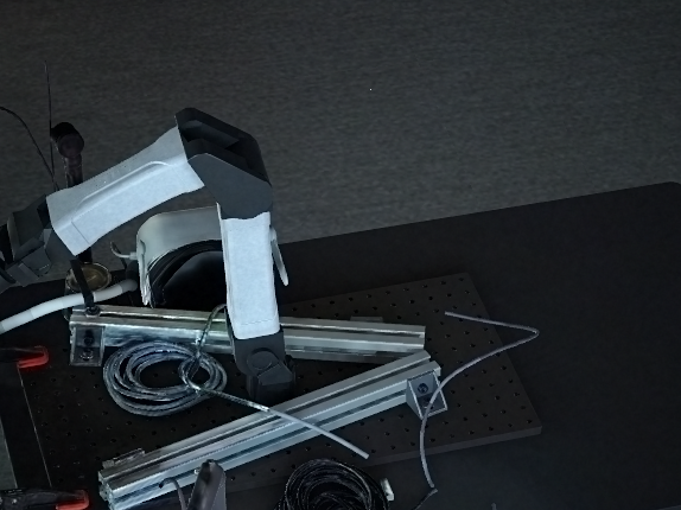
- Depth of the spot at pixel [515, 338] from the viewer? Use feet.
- 11.6 ft.
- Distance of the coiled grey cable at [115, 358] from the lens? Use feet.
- 11.3 ft.
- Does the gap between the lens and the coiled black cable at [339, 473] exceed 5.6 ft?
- Yes.
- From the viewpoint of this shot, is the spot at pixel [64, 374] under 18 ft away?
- Yes.
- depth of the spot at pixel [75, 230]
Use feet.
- 10.4 ft.
